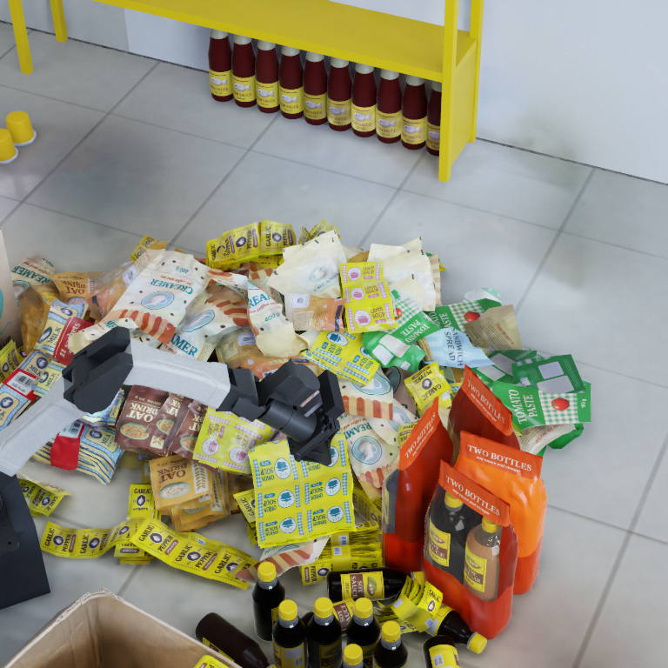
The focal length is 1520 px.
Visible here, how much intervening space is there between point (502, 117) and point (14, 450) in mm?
1668

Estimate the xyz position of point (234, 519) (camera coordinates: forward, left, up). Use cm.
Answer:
(288.8, 18.9, -35.3)

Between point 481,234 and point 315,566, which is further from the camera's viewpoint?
point 481,234

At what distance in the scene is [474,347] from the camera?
9.921ft

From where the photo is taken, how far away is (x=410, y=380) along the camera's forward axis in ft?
9.591

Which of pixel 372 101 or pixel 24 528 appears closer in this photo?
pixel 24 528

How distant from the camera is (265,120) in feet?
12.655

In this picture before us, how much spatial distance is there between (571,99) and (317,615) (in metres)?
1.592

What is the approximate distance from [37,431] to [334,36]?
1450 mm

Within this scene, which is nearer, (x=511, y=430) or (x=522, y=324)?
(x=511, y=430)

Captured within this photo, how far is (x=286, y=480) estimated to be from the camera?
9.234 feet

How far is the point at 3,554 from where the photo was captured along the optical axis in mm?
2651

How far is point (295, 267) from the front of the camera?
10.045 feet

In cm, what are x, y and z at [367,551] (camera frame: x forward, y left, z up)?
(274.2, -6.0, -39.3)

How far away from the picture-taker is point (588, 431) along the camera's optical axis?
3.042 m

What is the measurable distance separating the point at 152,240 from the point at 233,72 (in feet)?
2.280

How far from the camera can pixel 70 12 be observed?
410.0 centimetres
